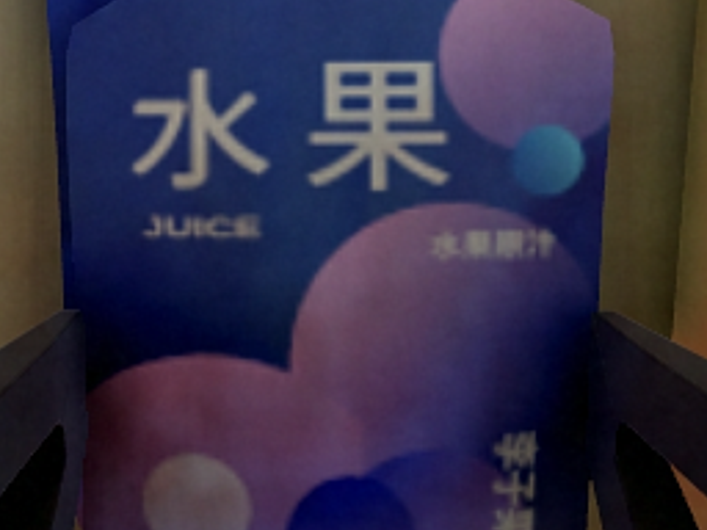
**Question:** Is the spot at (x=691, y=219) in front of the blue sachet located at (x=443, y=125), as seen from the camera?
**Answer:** No

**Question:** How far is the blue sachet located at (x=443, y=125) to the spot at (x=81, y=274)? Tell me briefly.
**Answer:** Around 48 mm.

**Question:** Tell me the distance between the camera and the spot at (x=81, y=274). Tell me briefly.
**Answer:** About 116 mm.

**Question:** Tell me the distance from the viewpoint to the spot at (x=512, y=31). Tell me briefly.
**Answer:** About 113 mm from the camera.

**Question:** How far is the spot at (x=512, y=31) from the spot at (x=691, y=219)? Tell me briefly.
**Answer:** About 60 mm apart.

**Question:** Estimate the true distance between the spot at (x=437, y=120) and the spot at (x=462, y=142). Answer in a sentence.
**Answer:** I'd say 4 mm.

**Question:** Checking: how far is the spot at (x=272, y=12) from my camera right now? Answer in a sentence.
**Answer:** It's roughly 112 mm from the lens.

